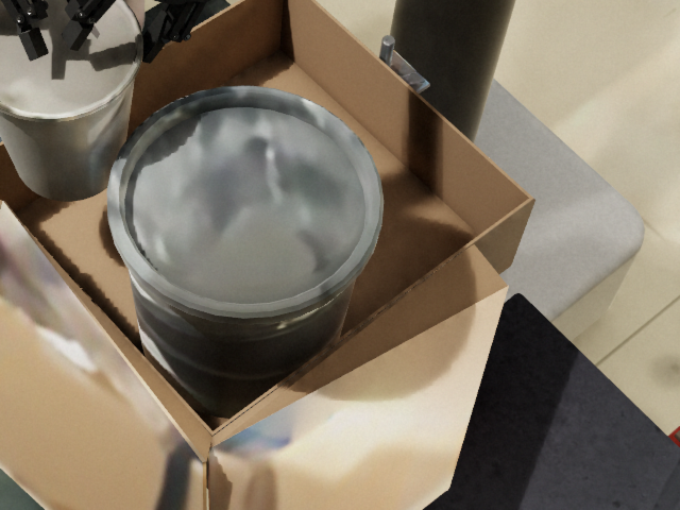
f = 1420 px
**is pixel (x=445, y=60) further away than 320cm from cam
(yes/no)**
no

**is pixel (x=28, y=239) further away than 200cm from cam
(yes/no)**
no

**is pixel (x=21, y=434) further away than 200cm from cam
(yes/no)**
no

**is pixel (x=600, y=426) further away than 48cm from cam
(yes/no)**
yes

